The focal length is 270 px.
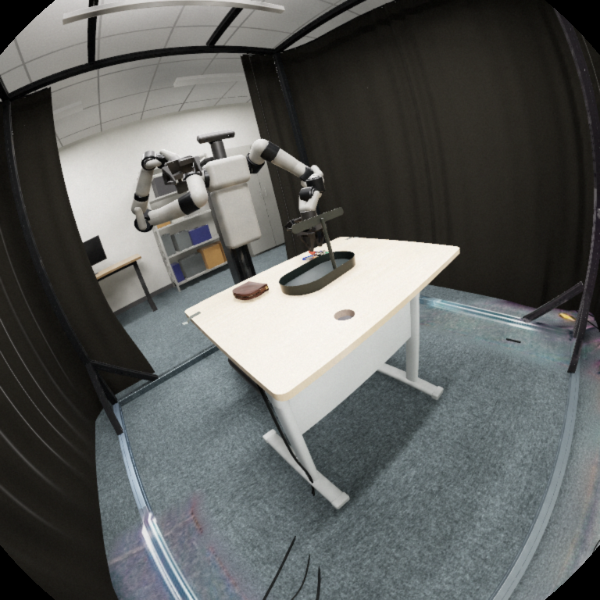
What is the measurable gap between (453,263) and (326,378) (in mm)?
1606

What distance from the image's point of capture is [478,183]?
1401 millimetres

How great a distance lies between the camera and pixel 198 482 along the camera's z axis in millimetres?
936

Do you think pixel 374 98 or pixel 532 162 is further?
pixel 374 98

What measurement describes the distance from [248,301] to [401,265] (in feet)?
1.581

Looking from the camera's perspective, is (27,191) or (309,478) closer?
(309,478)

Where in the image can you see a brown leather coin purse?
[240, 294]

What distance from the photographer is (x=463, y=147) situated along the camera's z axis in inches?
53.15

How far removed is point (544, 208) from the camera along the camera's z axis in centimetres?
111.7

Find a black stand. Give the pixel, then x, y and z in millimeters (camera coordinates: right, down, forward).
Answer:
[325,266], at (88, -118, 917)

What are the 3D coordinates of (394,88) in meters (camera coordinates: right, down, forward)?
(0.705, -1.570, 1.458)

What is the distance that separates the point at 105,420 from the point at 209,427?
901mm

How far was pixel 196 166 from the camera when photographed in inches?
30.85

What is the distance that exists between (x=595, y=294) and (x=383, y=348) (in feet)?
5.742

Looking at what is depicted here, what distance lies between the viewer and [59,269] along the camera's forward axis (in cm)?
126.0

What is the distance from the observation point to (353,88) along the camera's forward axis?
167.9 cm

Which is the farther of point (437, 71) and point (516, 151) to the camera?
point (437, 71)

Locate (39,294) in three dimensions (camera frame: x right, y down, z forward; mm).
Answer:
(-1652, -37, 1117)

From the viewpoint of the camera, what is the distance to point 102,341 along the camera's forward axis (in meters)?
1.551
